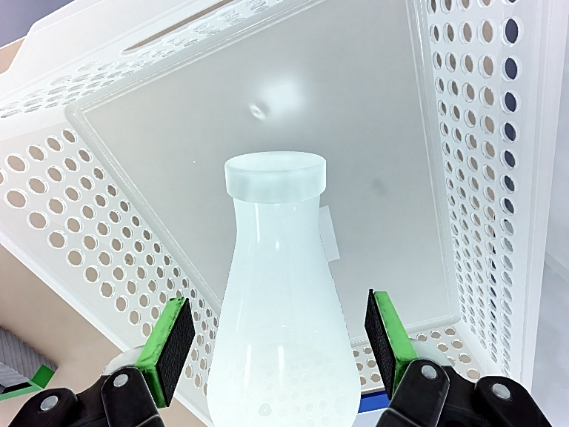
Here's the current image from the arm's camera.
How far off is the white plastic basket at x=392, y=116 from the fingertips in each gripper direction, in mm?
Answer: right: 64 mm, then up: 81 mm, then forward: 55 mm
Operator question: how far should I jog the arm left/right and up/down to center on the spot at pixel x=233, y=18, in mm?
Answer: left: 20 mm, then up: 124 mm
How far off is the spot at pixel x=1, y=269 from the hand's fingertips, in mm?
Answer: 232 mm
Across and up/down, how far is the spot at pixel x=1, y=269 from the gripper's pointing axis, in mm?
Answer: left: 217 mm, then down: 34 mm
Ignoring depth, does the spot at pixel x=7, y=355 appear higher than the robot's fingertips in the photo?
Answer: no
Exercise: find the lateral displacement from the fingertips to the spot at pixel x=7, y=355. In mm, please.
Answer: left: 242 mm
